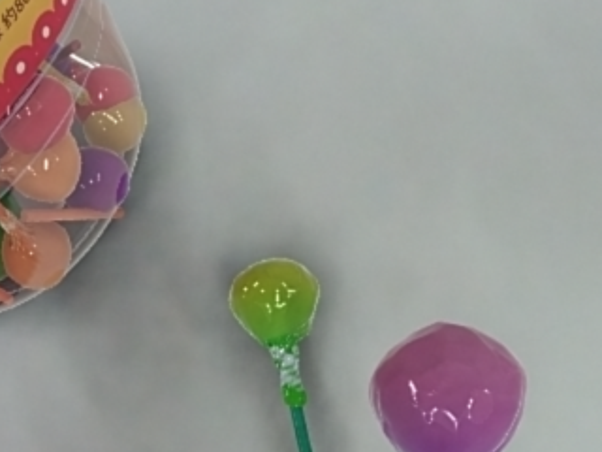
Question: Work out how far the purple lollipop at (424, 400) is from the green lollipop at (281, 292).
Answer: 8 centimetres

Question: How far into the scene is the purple lollipop at (424, 400), counting from the camera?
Answer: 8 centimetres

Question: What's the distance to the green lollipop at (281, 292) from the camera position?
Answer: 16 centimetres

Question: Which is at a greater distance from the camera, the spot at (572, 390) or the spot at (529, 193)?
Answer: the spot at (529, 193)

Question: how far away is the spot at (196, 330) from the camera in this shot
Answer: 19 centimetres

Question: What is the true 3D distance from the spot at (572, 390) to the spot at (491, 292)?
Answer: 4 centimetres

Question: I want to know how far the spot at (538, 189) is from the camera.
Answer: 19 centimetres

